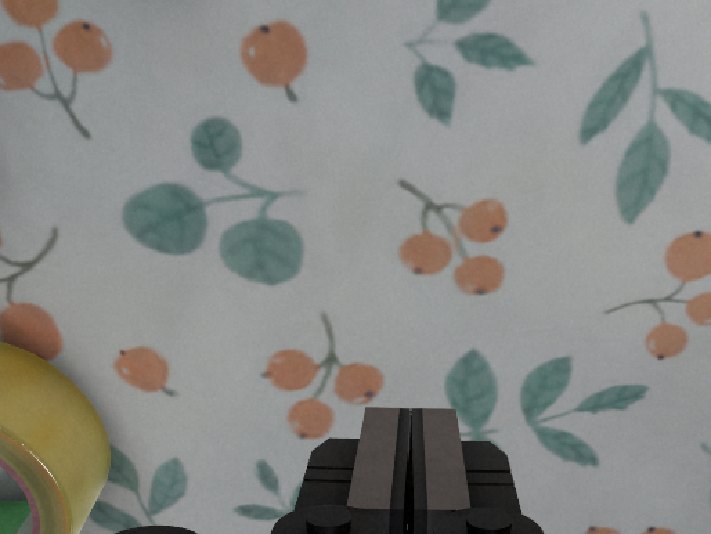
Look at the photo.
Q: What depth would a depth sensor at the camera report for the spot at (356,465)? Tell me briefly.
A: 13.3 cm, roughly.
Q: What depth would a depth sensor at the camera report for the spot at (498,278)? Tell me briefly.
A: 40.0 cm, roughly.
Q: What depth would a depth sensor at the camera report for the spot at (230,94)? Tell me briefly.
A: 37.7 cm, roughly.
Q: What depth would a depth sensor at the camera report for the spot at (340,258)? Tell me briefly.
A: 40.5 cm, roughly.
